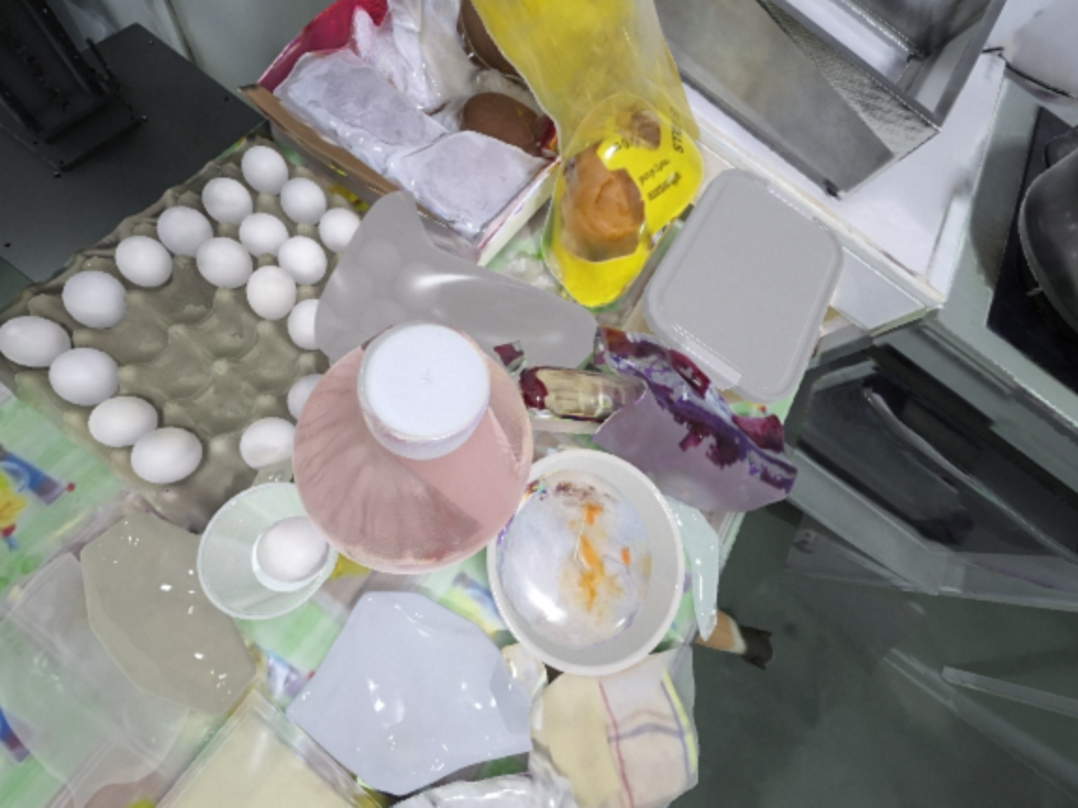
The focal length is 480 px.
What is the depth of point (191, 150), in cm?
93.9
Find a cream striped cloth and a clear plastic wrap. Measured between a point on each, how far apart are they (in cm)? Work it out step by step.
Cream striped cloth: at (614, 721), depth ≈ 39.1 cm
Clear plastic wrap: at (70, 678), depth ≈ 33.7 cm
Gap in the image plane ≈ 40.2 cm
Depth gap = 39.1 - 33.7 = 5.4 cm
Straight-line distance = √(gap in the image plane² + depth gap²) = √(40.2² + 5.4²) = 40.6 cm
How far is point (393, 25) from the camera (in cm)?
52.2
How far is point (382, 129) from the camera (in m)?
0.488
